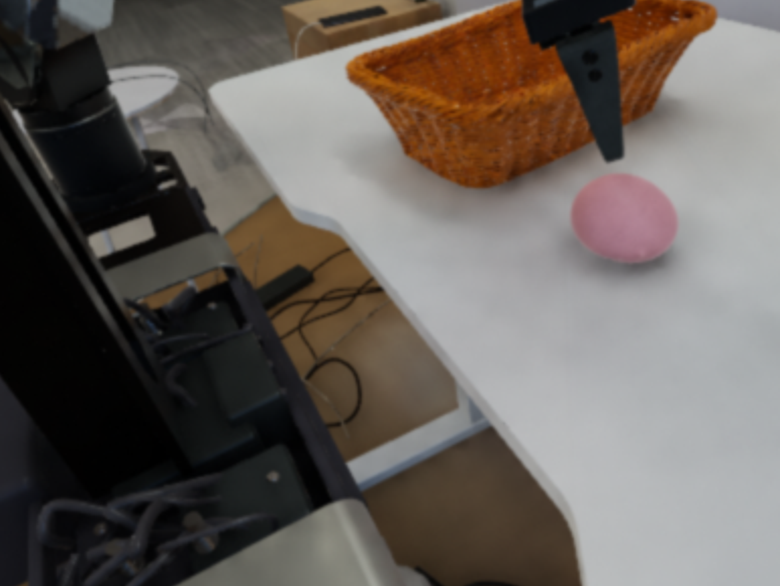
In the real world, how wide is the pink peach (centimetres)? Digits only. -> 6.7
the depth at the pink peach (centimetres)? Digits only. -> 38.2
